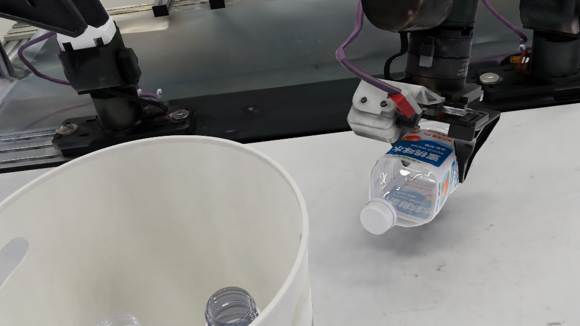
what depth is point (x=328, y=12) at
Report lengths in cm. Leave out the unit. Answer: 114.2
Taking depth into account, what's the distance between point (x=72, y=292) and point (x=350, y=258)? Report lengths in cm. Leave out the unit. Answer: 30.0
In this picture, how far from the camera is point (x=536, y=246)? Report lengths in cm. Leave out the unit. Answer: 59.7
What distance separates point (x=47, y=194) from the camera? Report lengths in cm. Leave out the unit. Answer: 37.2
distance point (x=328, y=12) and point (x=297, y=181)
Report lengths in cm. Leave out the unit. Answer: 51.8
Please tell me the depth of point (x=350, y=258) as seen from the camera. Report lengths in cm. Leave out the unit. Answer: 61.8
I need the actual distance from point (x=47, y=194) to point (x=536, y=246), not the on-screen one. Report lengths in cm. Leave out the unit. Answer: 46.3
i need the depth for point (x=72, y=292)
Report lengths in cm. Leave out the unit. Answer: 40.4
